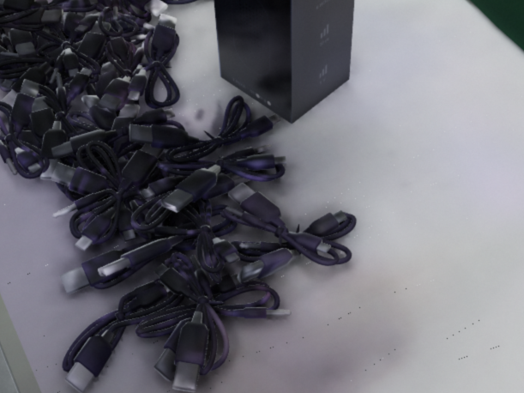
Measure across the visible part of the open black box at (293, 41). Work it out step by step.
Real size ≈ 8.7 cm
Edges: (216, 41), (351, 41)
Size in the image = 351 − 216 = 135 px
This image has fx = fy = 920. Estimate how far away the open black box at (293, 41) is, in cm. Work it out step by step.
Depth = focal length × real size / size in the image = 920 × 8.7 / 135 = 59.3 cm
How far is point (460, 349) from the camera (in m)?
0.485
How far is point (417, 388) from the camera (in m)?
0.473
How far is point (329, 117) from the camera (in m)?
0.597
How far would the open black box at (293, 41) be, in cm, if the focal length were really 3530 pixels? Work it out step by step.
Depth = focal length × real size / size in the image = 3530 × 8.7 / 135 = 227.5 cm
